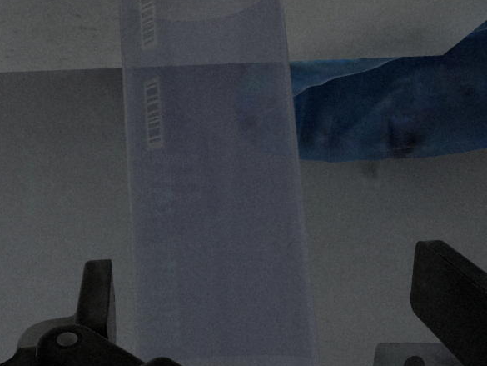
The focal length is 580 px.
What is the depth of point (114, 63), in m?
0.410
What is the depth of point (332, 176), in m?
1.036
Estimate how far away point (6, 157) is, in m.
0.660
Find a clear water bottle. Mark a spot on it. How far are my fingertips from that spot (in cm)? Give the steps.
Where the fingertips would meet: pixel (255, 260), depth ≈ 17.3 cm
Clear water bottle: pixel (222, 167), depth ≈ 21.1 cm
Ahead = object depth − fingertip depth = 21.1 − 17.3 = 3.8 cm
Right of the fingertips ≈ -0.6 cm
Down from the fingertips ≈ -2.9 cm
Distance = √(ahead² + right² + down²) = √(3.8² + (-0.6)² + (-2.9)²) = 4.8 cm
